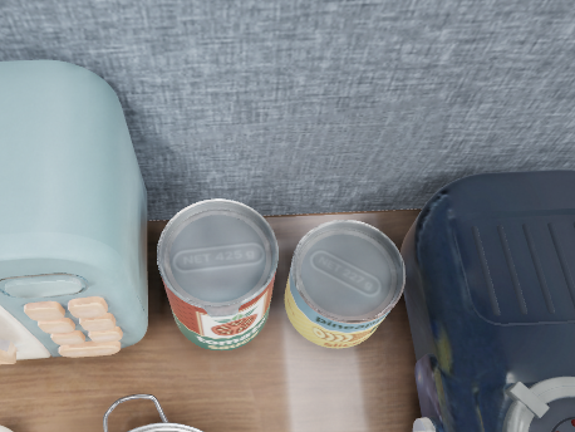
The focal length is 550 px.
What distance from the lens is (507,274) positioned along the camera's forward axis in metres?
0.35

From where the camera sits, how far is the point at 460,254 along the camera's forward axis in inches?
13.85

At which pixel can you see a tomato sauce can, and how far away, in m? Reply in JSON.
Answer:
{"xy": [211, 244], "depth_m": 0.303}

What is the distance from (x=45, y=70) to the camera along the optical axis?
25.5cm

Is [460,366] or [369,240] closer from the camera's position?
[460,366]

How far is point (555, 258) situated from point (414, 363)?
10.6cm

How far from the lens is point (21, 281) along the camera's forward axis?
0.742 ft

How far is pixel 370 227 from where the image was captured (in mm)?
342

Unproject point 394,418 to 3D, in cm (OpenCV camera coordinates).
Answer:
(6.6, 12.6, 33.9)

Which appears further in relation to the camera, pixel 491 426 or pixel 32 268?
pixel 491 426

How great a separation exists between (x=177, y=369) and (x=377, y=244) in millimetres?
149

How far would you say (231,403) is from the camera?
1.094 ft

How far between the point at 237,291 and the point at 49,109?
0.13 m

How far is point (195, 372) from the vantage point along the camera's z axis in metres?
0.34

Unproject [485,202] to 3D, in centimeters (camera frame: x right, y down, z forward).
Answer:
(12.4, -0.7, 36.8)

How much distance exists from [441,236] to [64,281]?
0.749 feet

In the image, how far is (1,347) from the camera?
0.29 metres
